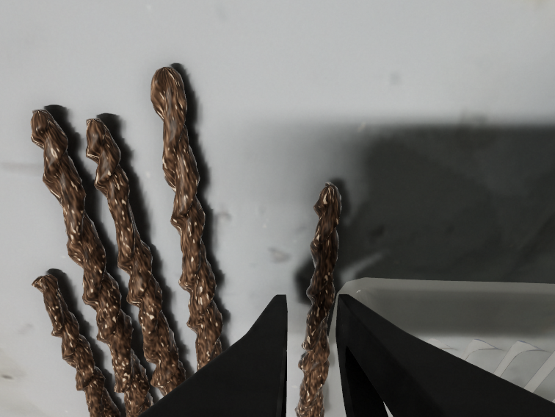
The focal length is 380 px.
How far back from the lens is pixel (177, 351)? -> 5.1 inches or so.
Checking: how far is the brown twisted stick at (55, 153) from my camera right now? -> About 3.3 inches from the camera.
Okay, pixel (328, 269) versus pixel (376, 349): which one's closer to the camera? -> Pixel (376, 349) is closest.
Which object has the greater depth, pixel (139, 404) or pixel (165, 104)? -> Probably pixel (139, 404).
how far away is pixel (352, 309) from the camera in this shot -> It's 3.5 inches away.
Determine whether pixel (383, 383) is positioned at a distance of less than 1 inch from the camera. Answer yes or no. -> No.
Please determine how far apart the brown twisted stick at (55, 153) and pixel (383, 383) are. -> They're about 3.2 inches apart.
